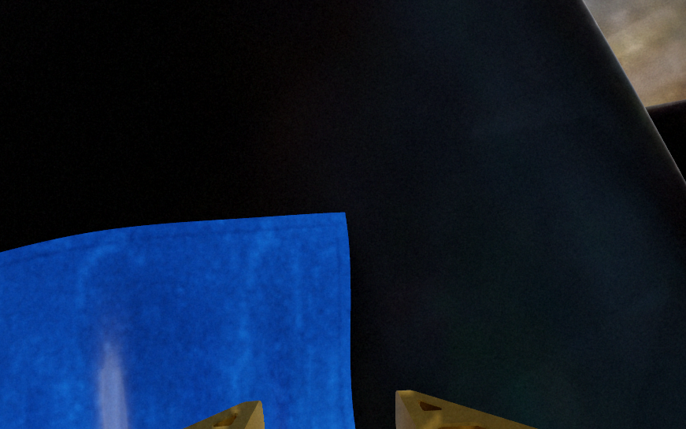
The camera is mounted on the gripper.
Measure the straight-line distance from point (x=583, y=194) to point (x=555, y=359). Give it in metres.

0.070 metres.

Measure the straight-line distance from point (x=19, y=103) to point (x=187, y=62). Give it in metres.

0.070 metres.

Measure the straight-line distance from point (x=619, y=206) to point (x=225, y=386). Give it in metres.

0.177 metres.

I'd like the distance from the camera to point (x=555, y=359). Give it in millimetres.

114 millimetres.

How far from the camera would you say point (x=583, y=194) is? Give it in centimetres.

12.6 centimetres.

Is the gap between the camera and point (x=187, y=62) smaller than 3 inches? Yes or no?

No.

